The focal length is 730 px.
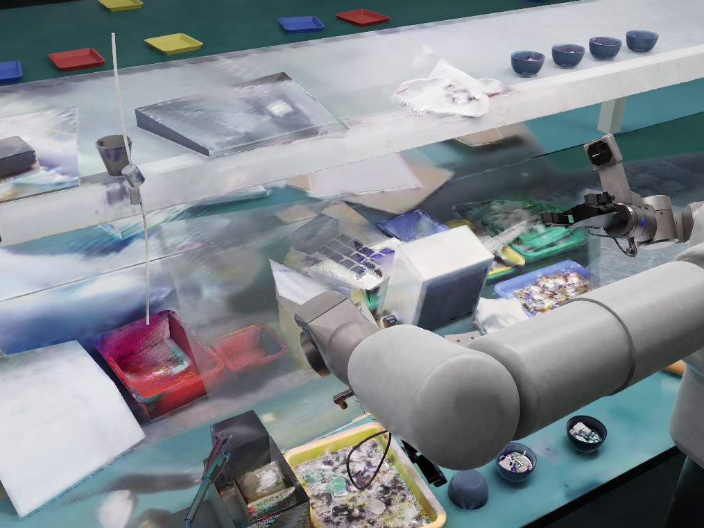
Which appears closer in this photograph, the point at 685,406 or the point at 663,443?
the point at 685,406

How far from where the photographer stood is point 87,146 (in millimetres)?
1077

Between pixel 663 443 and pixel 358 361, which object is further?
pixel 663 443

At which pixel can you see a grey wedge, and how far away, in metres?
(202, 124), 1.091 metres

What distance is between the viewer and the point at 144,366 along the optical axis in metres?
1.345

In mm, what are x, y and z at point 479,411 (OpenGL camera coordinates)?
(90, -104, -516)

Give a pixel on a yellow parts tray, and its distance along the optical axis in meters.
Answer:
(434, 511), 1.036 meters

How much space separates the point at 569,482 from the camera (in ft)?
3.644

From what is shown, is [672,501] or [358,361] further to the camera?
[672,501]

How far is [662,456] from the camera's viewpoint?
117.3cm

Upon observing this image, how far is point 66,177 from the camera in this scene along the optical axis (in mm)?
976

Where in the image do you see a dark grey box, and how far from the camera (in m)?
(265, 497), 0.944 m

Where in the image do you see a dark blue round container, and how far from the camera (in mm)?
[513, 456], 1130 mm

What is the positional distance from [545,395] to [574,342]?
0.058 m

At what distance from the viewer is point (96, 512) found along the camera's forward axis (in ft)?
3.502

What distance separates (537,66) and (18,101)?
0.907m

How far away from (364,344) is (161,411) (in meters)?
0.687

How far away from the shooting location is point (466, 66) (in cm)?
139.4

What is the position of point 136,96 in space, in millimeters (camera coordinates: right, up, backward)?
(-371, 288, -1261)

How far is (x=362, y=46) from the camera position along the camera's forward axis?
1515mm

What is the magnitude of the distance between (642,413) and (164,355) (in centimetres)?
85.5
